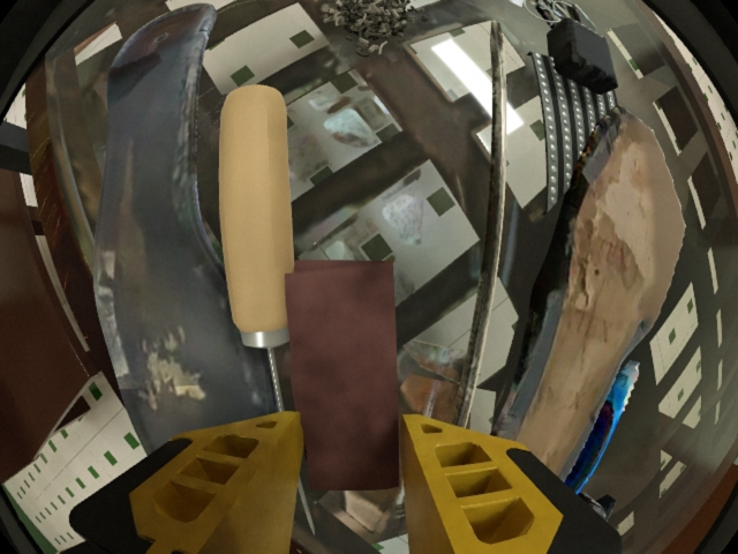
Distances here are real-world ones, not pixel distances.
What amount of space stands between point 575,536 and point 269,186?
0.340ft

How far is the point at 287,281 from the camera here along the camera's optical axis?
0.086m

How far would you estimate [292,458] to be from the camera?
0.075m

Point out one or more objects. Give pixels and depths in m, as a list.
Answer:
- black heel block (572, 37): 0.084 m
- awl (261, 236): 0.082 m
- long screwdriver (476, 328): 0.103 m
- red brown sandpaper (321, 323): 0.086 m
- tan insole (578, 289): 0.104 m

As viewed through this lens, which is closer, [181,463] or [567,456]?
[181,463]

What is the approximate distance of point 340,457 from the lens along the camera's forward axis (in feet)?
0.275

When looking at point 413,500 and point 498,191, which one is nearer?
point 413,500

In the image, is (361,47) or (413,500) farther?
(361,47)

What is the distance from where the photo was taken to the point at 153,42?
84 millimetres

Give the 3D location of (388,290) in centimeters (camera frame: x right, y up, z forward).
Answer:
(0.5, -0.4, 8.5)

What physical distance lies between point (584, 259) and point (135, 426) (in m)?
0.199

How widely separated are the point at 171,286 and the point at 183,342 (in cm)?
2.2

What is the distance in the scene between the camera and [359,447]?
8.3 centimetres

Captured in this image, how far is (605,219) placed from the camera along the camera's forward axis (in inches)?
3.97

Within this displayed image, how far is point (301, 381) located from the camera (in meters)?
0.086

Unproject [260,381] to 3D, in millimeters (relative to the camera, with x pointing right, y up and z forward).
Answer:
(-39, -37, 100)

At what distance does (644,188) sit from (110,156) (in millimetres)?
233

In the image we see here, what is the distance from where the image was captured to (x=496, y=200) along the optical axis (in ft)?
0.332
